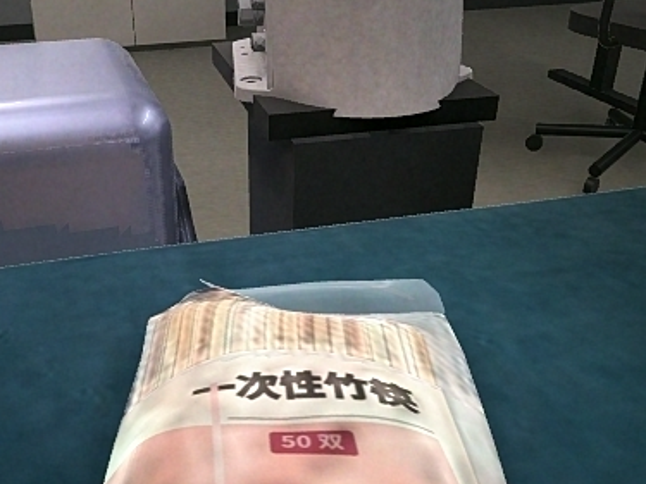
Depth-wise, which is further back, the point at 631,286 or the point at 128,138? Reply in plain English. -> The point at 128,138 sits farther back.
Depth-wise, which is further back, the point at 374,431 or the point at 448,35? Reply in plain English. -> The point at 448,35 sits farther back.
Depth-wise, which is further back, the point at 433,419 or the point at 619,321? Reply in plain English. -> The point at 619,321 sits farther back.
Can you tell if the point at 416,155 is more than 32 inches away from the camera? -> no
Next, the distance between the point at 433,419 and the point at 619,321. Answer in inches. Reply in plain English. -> Estimated: 5.2 inches.
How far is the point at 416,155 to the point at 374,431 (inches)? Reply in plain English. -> Looks like 13.6 inches.
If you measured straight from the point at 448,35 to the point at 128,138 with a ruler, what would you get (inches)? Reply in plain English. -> Roughly 9.3 inches.
